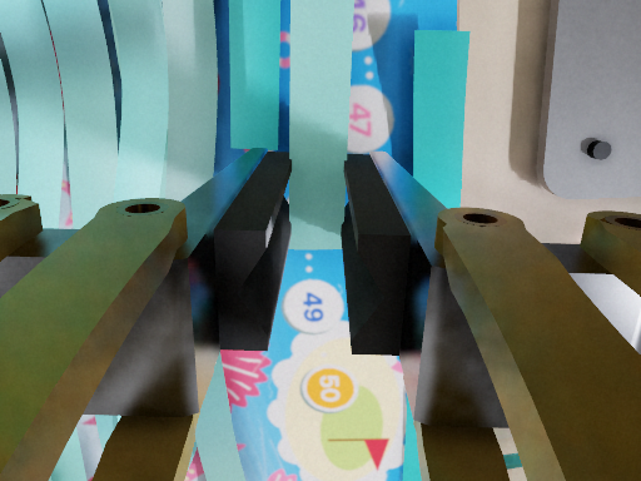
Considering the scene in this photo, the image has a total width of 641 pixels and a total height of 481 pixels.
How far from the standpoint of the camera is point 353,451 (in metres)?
0.19

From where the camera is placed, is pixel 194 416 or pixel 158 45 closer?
pixel 194 416

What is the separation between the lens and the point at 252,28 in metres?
0.14

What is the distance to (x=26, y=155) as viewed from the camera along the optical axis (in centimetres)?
15.4

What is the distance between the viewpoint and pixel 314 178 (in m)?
0.12

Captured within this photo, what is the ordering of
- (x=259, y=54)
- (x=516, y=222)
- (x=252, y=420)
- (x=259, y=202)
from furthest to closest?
(x=252, y=420), (x=259, y=54), (x=259, y=202), (x=516, y=222)

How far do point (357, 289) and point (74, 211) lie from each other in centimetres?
11.8

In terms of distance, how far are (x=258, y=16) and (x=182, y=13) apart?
2.3 cm

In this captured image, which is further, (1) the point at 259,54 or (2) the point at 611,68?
(2) the point at 611,68

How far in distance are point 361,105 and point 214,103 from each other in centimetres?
4.6

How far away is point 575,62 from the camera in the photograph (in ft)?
1.30

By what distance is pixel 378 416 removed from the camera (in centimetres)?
18.4

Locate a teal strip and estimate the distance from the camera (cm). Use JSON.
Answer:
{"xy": [248, 23], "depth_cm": 14.1}

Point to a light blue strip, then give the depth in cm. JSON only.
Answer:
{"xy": [321, 150], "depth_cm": 11.9}

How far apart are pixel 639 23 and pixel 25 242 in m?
0.48

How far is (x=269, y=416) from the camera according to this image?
0.606 feet

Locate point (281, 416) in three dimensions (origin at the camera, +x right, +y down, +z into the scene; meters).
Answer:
(-0.015, 0.069, 0.185)

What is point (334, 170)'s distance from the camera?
12.1 centimetres

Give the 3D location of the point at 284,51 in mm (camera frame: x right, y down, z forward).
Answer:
(-11, -58, 146)
